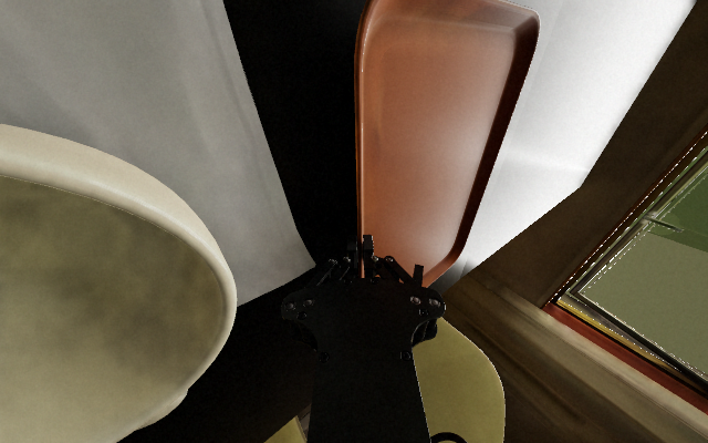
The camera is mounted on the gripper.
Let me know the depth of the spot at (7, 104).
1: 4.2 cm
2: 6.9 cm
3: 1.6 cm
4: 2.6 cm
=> 2: 6.9 cm
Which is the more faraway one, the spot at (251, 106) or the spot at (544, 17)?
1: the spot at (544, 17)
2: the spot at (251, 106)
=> 1: the spot at (544, 17)
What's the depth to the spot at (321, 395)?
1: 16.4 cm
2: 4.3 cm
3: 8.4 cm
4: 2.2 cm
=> 3: 8.4 cm
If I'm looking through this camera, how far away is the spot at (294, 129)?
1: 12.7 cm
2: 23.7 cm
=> 1: 12.7 cm
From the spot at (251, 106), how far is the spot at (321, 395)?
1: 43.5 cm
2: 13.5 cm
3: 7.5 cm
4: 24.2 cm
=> 2: 13.5 cm
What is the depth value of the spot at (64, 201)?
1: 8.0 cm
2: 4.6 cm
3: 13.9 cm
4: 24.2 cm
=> 1: 8.0 cm
